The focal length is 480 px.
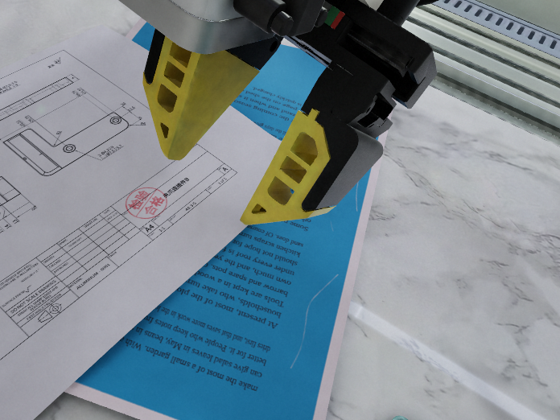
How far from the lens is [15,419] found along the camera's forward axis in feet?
0.65

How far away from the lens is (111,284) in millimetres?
240

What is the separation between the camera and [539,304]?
27.8cm

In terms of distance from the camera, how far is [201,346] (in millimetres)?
231

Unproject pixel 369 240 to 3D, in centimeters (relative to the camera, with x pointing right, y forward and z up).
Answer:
(5.3, 28.7, -1.8)

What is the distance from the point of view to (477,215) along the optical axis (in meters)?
0.31

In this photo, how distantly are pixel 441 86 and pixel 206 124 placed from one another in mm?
271

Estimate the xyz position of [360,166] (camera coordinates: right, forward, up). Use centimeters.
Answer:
(3.3, 19.8, 1.8)

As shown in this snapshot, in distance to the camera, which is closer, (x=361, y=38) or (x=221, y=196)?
(x=361, y=38)

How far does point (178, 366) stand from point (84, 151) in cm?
14.7

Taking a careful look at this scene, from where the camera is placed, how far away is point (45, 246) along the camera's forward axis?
0.25 meters

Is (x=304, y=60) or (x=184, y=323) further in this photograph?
(x=304, y=60)

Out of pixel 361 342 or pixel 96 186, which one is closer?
pixel 361 342

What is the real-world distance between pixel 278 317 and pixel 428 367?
0.08 metres

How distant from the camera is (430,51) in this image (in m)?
0.16

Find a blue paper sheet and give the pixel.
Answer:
(212, 367)

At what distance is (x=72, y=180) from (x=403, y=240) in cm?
19.9

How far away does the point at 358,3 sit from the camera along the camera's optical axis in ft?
0.54
